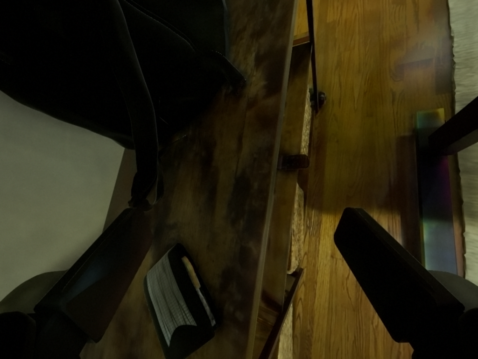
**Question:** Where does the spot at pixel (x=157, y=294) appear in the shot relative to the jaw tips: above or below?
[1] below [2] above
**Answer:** [1] below

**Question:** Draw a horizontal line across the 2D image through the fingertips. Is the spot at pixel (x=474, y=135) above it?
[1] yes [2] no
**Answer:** [1] yes

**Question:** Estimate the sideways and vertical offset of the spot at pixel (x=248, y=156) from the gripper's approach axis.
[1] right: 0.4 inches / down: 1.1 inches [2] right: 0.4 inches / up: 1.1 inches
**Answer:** [1] right: 0.4 inches / down: 1.1 inches

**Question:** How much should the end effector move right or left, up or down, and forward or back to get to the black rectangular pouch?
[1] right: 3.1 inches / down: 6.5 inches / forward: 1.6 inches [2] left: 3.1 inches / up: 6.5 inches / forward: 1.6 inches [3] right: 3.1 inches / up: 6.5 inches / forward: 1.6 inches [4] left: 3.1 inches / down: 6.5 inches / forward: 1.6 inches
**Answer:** [4] left: 3.1 inches / down: 6.5 inches / forward: 1.6 inches

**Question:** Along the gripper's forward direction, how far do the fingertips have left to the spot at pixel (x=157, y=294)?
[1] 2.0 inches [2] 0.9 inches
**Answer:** [1] 2.0 inches

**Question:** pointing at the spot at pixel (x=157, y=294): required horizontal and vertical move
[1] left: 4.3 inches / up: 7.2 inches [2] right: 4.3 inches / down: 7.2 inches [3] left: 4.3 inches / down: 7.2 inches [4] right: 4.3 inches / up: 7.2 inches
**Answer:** [3] left: 4.3 inches / down: 7.2 inches

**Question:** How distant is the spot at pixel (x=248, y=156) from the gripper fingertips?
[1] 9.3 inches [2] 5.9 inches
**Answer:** [2] 5.9 inches

